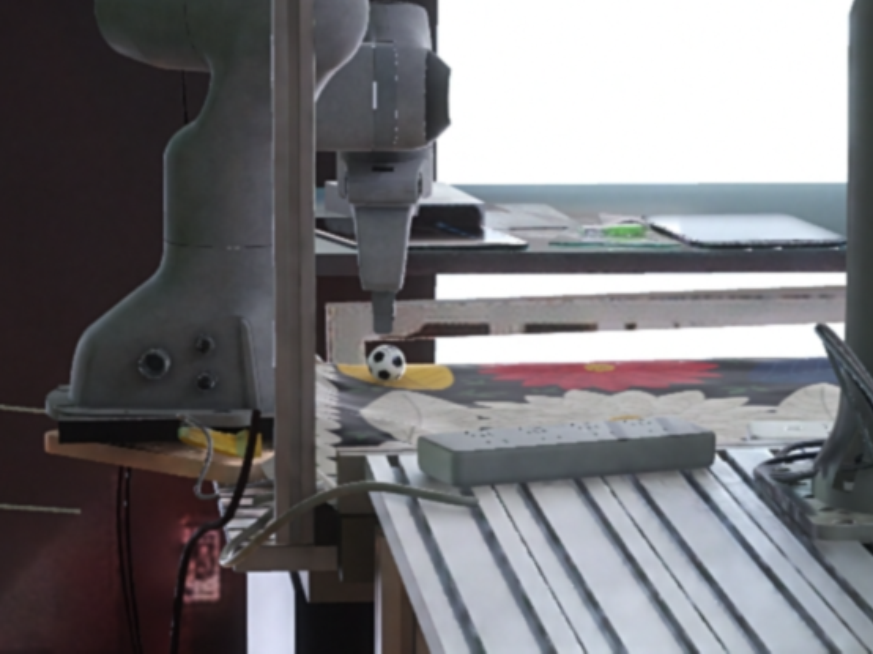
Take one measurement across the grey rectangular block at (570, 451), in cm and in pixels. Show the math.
Physical span ≈ 21.1 cm
Edge pixels: (417, 463), (715, 440)
Span in the image = √((715 − 417)² + (463 − 440)²) = 299 px
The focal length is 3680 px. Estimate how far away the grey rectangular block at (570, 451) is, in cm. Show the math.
Distance from the camera = focal length × physical span / span in the image = 3680 × 21.1 / 299 = 259.7 cm
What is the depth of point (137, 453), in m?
2.968
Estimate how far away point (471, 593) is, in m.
2.206
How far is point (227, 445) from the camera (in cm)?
292.4
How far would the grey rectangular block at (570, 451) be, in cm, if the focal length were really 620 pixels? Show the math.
Distance from the camera = focal length × physical span / span in the image = 620 × 21.1 / 299 = 43.8 cm
